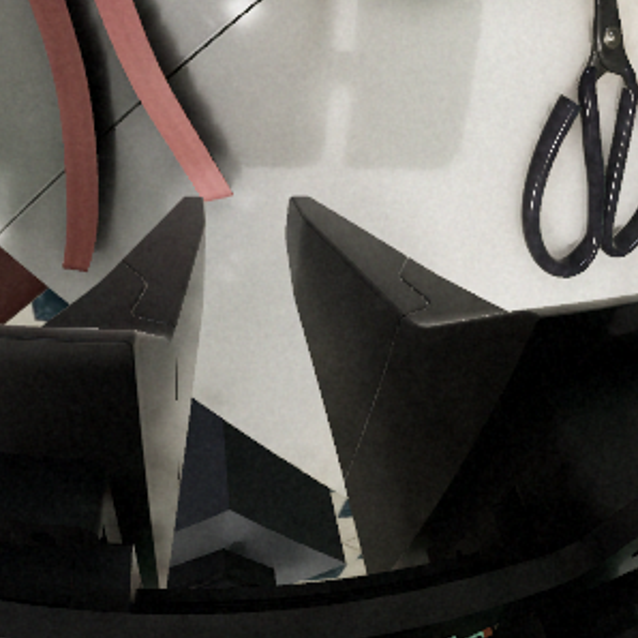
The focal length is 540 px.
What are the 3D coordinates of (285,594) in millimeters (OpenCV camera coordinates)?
(-2, 27, 48)

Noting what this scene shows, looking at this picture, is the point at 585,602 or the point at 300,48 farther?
the point at 300,48

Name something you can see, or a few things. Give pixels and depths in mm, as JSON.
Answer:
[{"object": "black scissors", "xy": [604, 50], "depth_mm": 165}, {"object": "pinkish-red strip", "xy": [142, 65], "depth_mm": 135}]

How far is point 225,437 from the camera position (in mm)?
356

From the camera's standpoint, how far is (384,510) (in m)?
0.077

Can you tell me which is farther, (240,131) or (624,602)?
(240,131)

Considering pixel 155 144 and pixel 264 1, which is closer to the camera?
pixel 264 1

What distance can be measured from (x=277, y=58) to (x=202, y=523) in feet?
0.903

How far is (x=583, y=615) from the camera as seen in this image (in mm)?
48

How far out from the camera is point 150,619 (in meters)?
0.033

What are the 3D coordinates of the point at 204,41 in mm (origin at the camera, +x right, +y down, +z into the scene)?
(-32, -81, 141)

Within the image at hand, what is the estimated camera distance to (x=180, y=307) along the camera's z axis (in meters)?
0.065

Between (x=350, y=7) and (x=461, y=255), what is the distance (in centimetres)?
11.0

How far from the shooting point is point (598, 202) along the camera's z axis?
0.674 feet

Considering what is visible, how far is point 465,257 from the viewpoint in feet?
0.717

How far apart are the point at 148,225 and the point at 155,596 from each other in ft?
0.495

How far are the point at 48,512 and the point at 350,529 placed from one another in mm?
1486

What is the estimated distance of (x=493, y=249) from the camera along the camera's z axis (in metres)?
0.220
